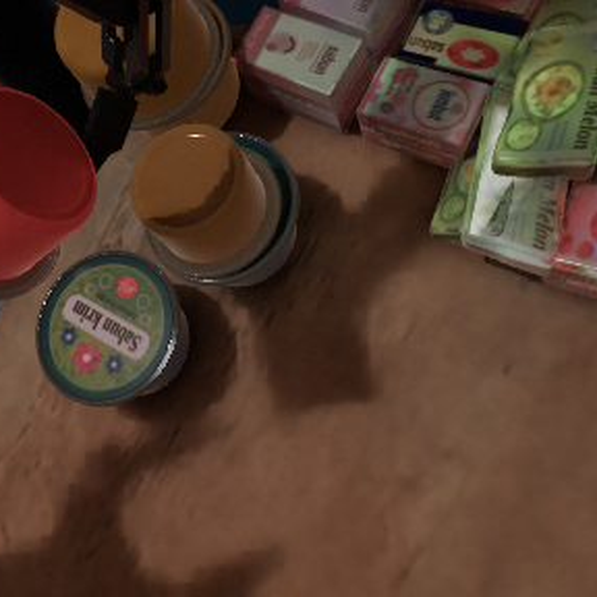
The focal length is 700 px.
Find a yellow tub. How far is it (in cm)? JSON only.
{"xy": [222, 214], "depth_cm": 42.0}
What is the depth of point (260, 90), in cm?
54.6
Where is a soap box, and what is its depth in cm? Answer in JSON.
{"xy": [314, 48], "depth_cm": 49.5}
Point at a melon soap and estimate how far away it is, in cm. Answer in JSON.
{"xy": [569, 106], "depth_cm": 40.9}
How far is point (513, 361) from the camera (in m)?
0.45
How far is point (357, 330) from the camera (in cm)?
49.4
